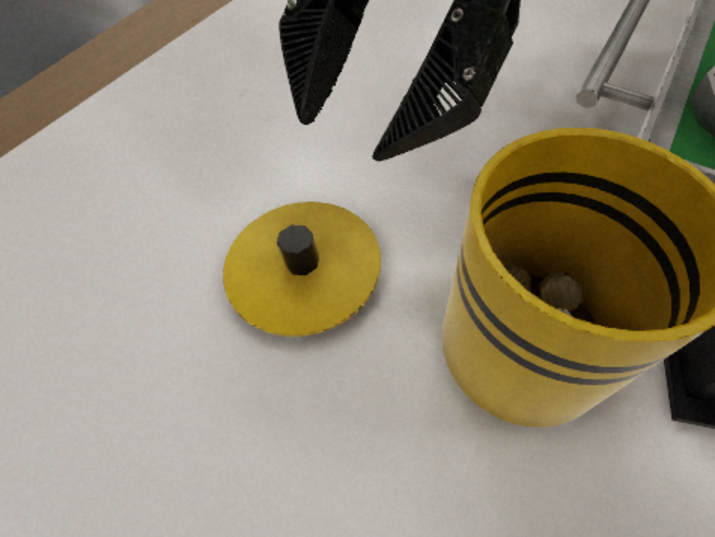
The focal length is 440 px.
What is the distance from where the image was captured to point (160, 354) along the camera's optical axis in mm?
234

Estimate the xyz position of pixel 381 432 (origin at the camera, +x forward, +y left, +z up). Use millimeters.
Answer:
(204, -12, -76)

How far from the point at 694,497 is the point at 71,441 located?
279 mm

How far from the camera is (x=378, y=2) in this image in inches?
15.98

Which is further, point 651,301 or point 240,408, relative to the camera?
point 240,408

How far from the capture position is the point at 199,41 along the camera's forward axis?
15.25 inches

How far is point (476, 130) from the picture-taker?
1.003ft

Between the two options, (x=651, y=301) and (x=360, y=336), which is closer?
(x=651, y=301)

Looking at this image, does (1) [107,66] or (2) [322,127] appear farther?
(1) [107,66]

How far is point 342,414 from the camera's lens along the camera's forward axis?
210mm

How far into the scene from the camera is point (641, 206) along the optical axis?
0.531 feet

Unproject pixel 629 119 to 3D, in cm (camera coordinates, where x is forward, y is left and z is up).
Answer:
(30.1, -20.0, 10.9)

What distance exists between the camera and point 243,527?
189 mm

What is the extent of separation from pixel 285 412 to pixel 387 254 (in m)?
0.102

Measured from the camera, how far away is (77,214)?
0.289 meters

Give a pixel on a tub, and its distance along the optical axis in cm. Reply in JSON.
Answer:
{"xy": [657, 276], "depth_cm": 16.6}

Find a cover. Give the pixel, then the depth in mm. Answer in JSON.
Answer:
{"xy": [277, 289], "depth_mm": 239}

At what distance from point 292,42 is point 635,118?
0.250 meters

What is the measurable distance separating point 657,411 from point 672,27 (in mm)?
348
